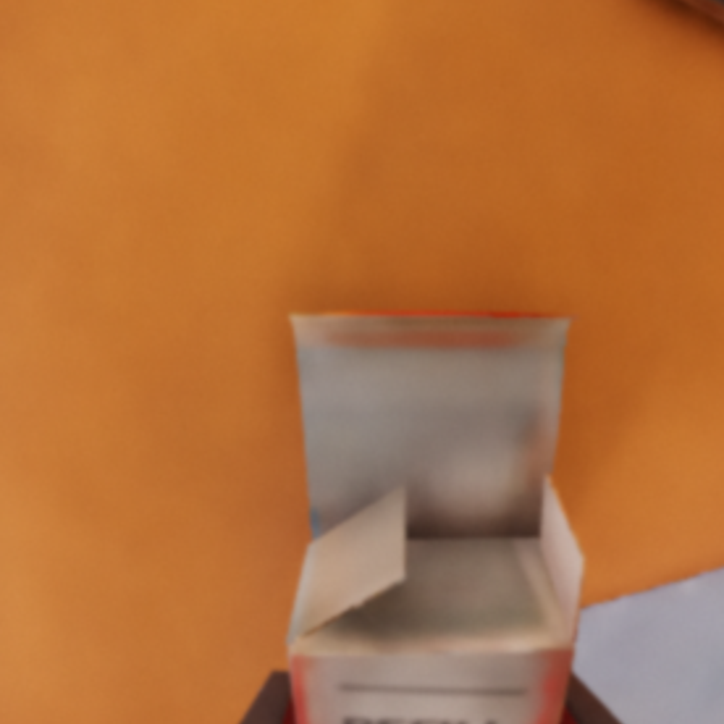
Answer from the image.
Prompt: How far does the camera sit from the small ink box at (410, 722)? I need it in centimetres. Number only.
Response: 8.8

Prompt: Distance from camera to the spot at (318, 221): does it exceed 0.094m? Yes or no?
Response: Yes.

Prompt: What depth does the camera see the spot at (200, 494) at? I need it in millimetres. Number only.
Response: 170

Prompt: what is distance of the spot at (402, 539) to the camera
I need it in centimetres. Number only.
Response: 9.1

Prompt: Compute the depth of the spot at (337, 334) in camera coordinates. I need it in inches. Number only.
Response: 4.0

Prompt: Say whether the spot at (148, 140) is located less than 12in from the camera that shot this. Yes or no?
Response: Yes.

